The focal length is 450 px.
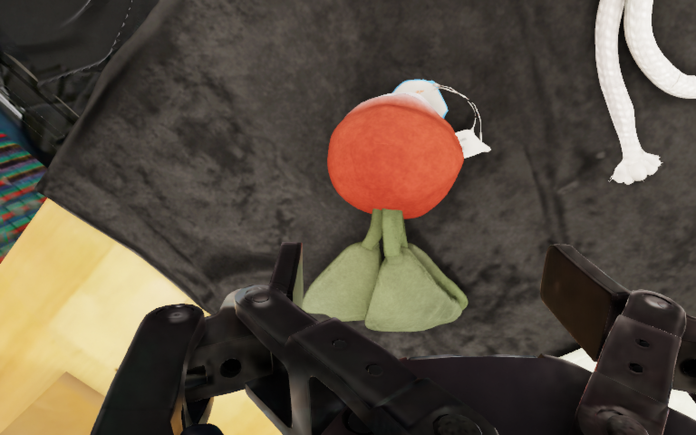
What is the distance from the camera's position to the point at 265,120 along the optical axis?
12.94 inches

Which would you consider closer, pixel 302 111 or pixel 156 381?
pixel 156 381

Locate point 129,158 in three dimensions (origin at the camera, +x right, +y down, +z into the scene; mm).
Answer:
(-171, -46, 350)

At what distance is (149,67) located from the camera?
32.1 cm

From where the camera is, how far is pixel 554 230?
0.330 metres

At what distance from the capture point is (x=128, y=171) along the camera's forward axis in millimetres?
355

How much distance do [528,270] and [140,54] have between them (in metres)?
0.327

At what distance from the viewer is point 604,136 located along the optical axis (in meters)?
0.299

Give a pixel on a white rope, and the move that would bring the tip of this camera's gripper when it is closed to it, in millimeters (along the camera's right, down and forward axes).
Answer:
(605, 22), offset (130, -131, 100)

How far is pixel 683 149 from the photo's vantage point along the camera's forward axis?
295 mm

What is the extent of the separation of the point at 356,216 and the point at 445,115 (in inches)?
3.90

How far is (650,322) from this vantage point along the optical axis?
0.106m

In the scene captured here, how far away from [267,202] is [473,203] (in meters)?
0.157

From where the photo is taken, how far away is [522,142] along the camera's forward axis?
31.1 centimetres

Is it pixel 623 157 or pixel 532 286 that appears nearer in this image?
pixel 623 157

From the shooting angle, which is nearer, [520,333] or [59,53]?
[520,333]

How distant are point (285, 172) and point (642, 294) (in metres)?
0.263

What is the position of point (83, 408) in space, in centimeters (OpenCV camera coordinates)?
(-24.9, 17.9, 42.2)
